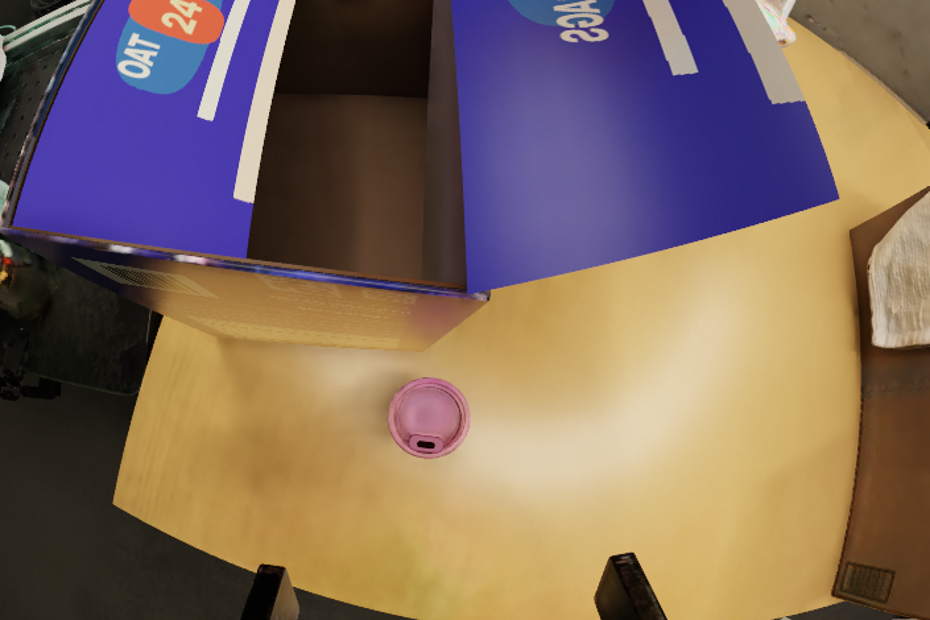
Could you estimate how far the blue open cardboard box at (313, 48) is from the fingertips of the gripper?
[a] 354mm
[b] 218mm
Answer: a
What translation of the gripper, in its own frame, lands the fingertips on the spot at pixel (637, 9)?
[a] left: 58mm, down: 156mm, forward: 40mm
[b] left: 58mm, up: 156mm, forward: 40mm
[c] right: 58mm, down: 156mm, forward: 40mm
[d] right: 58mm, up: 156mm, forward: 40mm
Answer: d
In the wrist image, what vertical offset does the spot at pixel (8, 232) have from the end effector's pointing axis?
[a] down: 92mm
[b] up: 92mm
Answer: b
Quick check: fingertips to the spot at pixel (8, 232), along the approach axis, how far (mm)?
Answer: 16mm
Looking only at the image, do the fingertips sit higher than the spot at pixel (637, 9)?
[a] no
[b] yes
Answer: a
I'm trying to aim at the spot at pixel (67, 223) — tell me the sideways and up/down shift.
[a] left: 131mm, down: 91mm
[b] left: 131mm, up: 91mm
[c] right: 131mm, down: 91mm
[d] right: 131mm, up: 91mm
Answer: b
